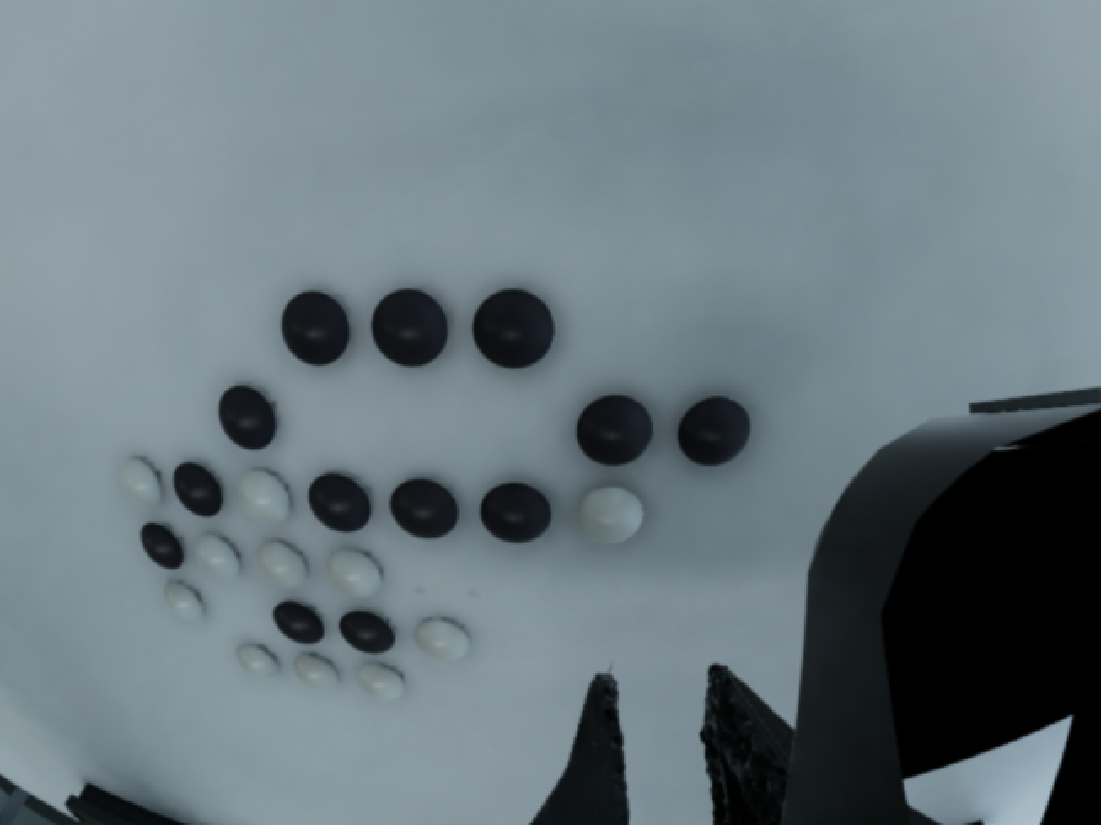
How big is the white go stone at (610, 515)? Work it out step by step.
Actual size ≈ 1.7 cm
Endpoints: (576, 515), (642, 515)
Size in pixels = 642 - 576 = 66 px
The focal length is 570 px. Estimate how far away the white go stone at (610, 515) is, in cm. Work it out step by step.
Depth = focal length · actual size / size in pixels = 570 · 1.7 / 66 = 14.7 cm
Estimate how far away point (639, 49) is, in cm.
10.6
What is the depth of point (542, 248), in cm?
12.2
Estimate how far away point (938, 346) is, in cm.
12.8
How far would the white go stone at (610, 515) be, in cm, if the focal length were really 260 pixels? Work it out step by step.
Depth = focal length · actual size / size in pixels = 260 · 1.7 / 66 = 6.7 cm
